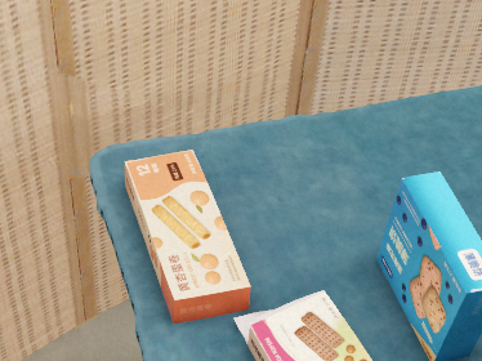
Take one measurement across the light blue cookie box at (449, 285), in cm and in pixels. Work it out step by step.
Physical span ≈ 19.1 cm
Endpoints: (398, 189), (478, 340)
Apparent span = √((478 − 398)² + (340 − 189)²) = 171 px
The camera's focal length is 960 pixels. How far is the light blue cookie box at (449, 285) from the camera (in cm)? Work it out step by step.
Depth = focal length × physical span ÷ apparent span = 960 × 19.1 ÷ 171 = 107.2 cm
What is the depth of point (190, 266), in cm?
110.2
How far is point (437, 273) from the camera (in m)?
1.04
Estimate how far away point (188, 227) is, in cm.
113.8
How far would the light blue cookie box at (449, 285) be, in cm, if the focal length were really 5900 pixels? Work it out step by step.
Depth = focal length × physical span ÷ apparent span = 5900 × 19.1 ÷ 171 = 659.0 cm
